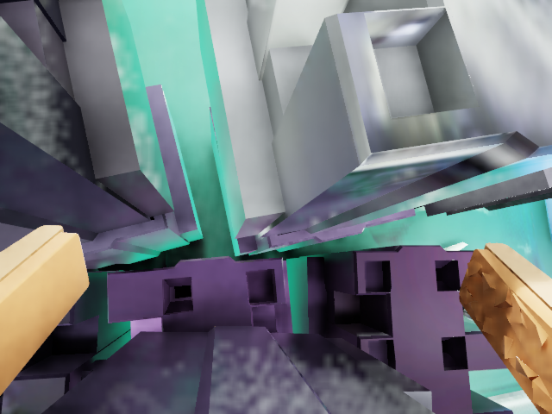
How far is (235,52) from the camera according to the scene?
0.105 meters

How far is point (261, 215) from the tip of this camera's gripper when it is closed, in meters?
0.032

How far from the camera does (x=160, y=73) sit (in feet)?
1.012

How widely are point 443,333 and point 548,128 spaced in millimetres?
155

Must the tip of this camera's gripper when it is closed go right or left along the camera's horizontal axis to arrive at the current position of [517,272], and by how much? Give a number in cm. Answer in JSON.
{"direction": "right", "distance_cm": 4.0}

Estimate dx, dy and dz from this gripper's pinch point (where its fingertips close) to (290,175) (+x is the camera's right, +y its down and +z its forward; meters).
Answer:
(0.004, -0.019, 0.019)

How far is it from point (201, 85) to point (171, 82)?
26 millimetres

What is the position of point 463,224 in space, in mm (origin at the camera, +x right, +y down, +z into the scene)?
(180, 17, 331)

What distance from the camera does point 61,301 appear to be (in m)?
0.060

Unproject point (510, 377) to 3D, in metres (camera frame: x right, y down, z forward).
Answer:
(0.212, 0.154, 0.313)

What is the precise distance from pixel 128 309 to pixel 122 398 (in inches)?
3.30

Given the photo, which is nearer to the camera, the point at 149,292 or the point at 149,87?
the point at 149,292

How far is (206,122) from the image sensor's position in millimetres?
308

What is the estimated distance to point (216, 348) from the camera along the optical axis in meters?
0.116

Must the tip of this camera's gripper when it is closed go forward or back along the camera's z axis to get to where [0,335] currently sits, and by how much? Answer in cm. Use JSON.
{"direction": "back", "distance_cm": 2.1}

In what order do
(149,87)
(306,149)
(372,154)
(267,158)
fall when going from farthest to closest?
1. (149,87)
2. (267,158)
3. (306,149)
4. (372,154)

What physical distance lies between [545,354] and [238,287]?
132mm

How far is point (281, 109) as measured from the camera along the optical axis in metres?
0.088

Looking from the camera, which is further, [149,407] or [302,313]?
[302,313]

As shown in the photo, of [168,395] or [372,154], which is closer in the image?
[372,154]

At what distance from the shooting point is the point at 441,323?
7.02 inches

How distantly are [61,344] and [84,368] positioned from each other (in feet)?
0.093

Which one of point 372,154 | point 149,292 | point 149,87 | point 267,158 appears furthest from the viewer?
point 149,87

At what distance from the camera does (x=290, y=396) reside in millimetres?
76

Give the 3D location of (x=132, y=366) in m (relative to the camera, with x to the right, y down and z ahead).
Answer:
(-0.043, 0.047, 0.103)

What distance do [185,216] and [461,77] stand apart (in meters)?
0.190

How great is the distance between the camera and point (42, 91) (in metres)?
0.071
